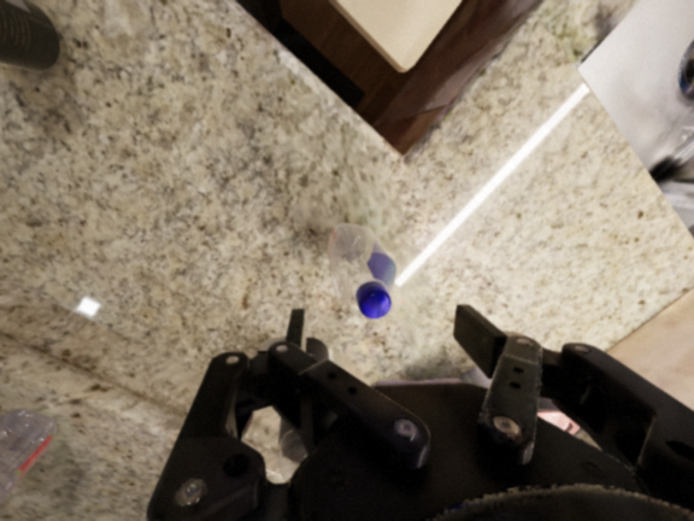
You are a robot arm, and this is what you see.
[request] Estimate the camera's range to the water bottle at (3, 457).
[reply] Depth: 27.2cm.
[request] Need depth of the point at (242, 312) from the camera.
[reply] It's roughly 43.4cm from the lens.
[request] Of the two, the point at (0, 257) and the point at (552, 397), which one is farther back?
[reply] Probably the point at (0, 257).
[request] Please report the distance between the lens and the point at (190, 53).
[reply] Looks like 30.1cm.
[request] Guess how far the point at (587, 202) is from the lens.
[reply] I'd estimate 44.0cm.
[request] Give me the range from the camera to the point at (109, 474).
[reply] It's 37.5cm away.
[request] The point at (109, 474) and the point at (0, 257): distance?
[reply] Just about 34.3cm.
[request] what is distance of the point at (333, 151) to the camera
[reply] Close to 36.2cm.
